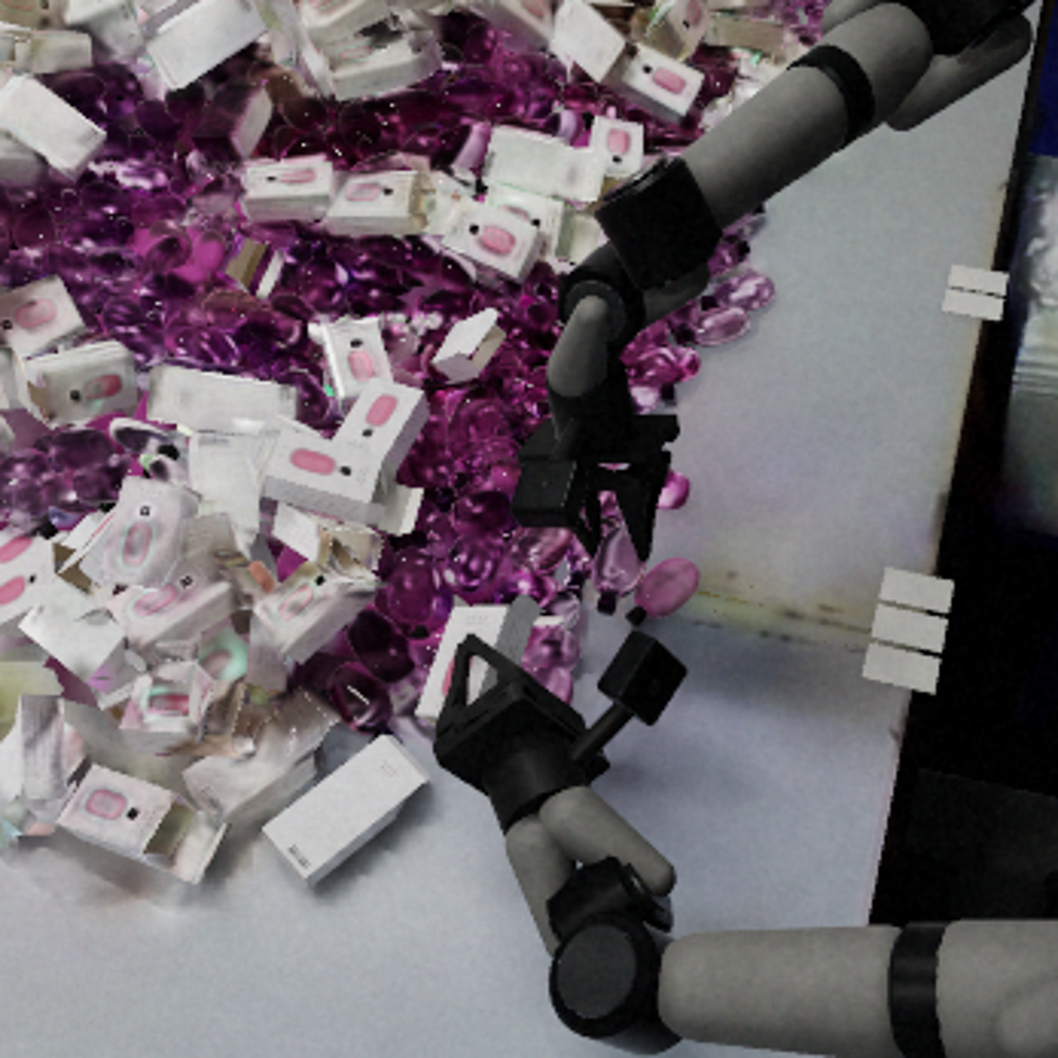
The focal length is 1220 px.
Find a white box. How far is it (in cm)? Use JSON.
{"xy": [364, 812], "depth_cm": 85.2}
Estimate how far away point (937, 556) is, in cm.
103.4
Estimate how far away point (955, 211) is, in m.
1.288
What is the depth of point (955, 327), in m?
1.182
